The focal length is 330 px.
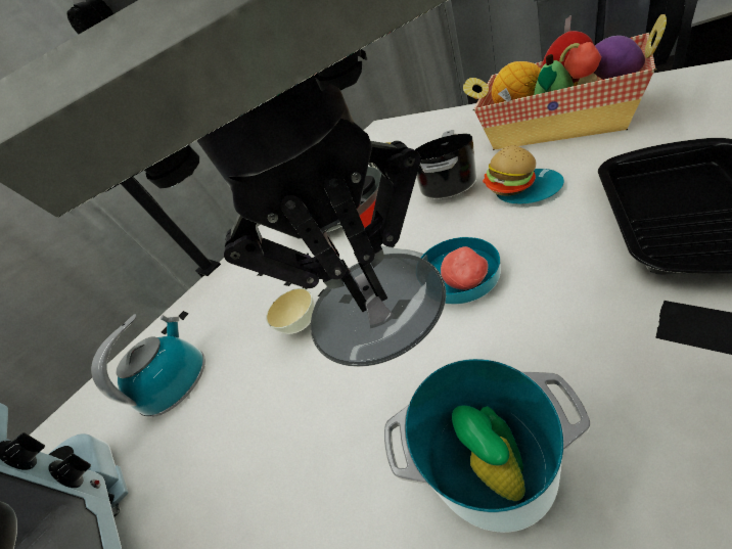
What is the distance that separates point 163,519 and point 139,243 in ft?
2.515

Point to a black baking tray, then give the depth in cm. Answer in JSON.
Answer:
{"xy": [651, 204], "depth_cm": 44.6}

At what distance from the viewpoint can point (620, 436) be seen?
28.3 centimetres

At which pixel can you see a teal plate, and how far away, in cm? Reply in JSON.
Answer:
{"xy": [538, 191], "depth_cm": 54.9}

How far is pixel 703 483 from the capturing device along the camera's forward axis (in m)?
0.246

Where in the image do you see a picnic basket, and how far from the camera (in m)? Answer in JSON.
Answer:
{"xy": [530, 113], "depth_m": 0.615}

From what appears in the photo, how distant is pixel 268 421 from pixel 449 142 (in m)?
0.579

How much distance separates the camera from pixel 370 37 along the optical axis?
8.3cm

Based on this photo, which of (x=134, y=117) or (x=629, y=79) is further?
(x=629, y=79)

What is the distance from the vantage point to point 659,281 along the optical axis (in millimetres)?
368

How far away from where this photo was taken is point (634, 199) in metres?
0.463

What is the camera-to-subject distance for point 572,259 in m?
0.431

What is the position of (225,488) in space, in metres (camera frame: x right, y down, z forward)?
(-0.163, 0.248, 0.374)

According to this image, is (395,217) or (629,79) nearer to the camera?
(395,217)

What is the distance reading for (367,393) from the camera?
39.7 cm

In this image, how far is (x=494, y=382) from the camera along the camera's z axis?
305mm

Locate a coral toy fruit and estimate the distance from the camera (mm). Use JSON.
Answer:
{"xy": [582, 64], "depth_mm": 543}

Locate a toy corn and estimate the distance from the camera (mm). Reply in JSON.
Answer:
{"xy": [490, 445], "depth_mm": 268}

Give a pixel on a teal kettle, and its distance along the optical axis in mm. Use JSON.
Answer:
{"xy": [173, 361], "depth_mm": 495}

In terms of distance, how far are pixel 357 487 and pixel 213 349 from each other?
36.2 centimetres

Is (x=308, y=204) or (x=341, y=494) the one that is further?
(x=341, y=494)

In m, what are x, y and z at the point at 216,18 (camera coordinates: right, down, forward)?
(-0.031, -0.053, 0.069)

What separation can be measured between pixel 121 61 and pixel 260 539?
15.87 inches
